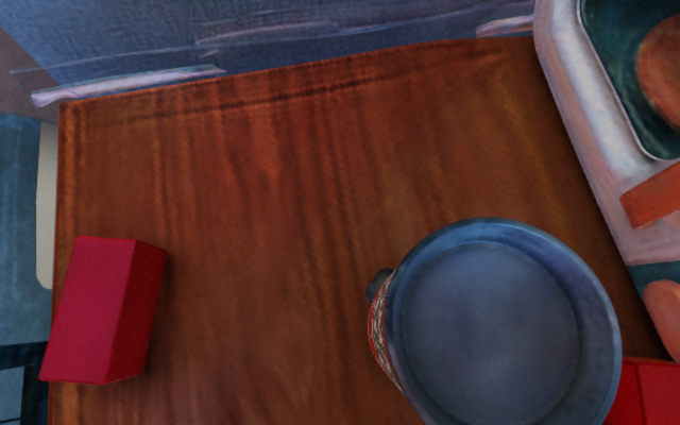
Compute the norm of the vector from the tomato sauce can at (502,283) to the long red block at (122,274). In mm, please. Answer in JSON.
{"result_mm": 155}

At what distance from the camera does pixel (410,362) appear (mm)? Answer in JSON.
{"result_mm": 108}

Between pixel (463,278) and pixel (340,159), what's the distance (mm)? Answer in JSON.
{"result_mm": 110}

How far back from the lens is the long red block at (122,274) (mm)? Answer in JSON.
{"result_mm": 157}

